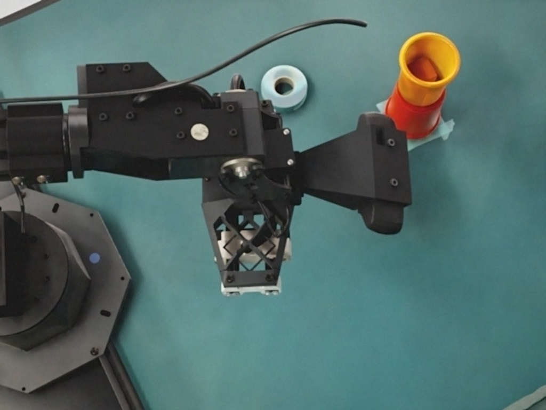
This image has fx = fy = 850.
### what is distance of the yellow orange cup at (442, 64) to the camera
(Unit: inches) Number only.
34.5

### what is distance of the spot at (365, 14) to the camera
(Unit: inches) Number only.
39.6

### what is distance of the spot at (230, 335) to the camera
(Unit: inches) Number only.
35.2

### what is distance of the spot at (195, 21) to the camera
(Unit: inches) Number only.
39.6

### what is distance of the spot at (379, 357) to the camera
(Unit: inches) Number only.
34.9

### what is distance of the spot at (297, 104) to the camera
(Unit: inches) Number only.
37.8

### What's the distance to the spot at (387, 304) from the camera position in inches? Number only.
35.5

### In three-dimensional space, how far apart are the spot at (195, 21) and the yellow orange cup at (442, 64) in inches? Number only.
12.0

